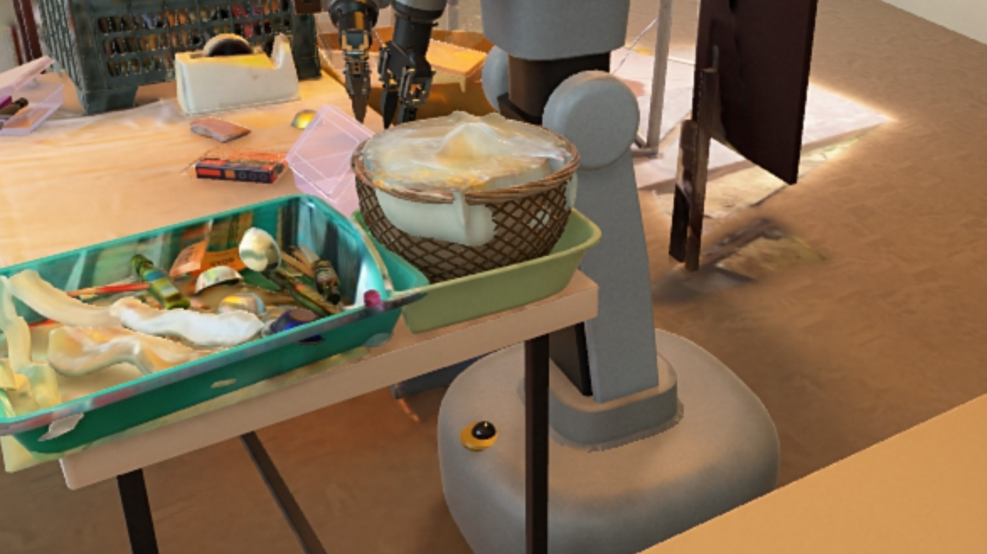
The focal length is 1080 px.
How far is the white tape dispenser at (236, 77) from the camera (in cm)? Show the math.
Physical size ≈ 19.7 cm
Edge pixels: (177, 89), (294, 66)
Size in pixels = √((294 - 177)² + (89 - 66)²) = 119 px
Depth = focal length · physical size / size in pixels = 1080 · 19.7 / 119 = 178.8 cm
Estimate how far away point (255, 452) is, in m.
1.837
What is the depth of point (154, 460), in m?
1.094
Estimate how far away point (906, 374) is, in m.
2.481
